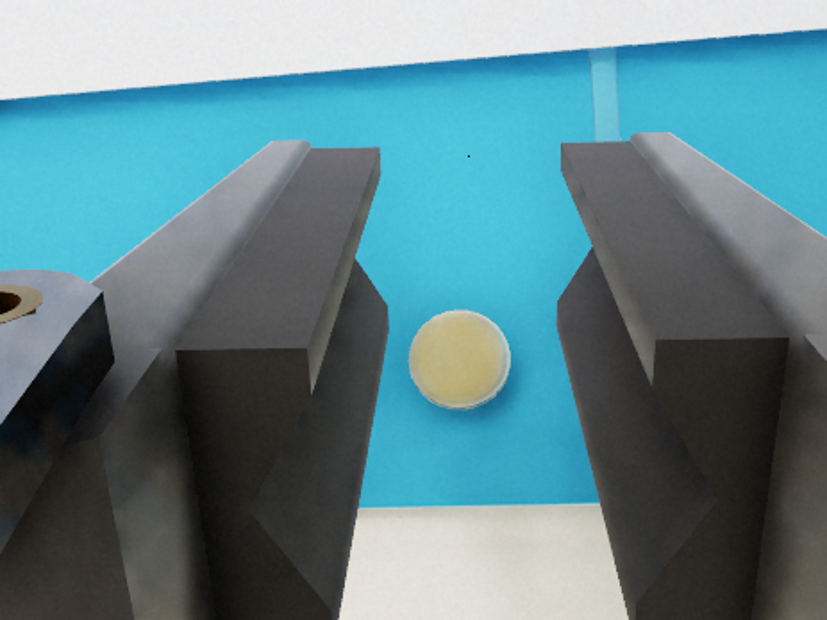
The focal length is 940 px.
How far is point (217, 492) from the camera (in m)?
0.06
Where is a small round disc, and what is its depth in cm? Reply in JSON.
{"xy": [443, 372], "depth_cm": 13.2}
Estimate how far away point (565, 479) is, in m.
0.13
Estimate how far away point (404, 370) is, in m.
0.14
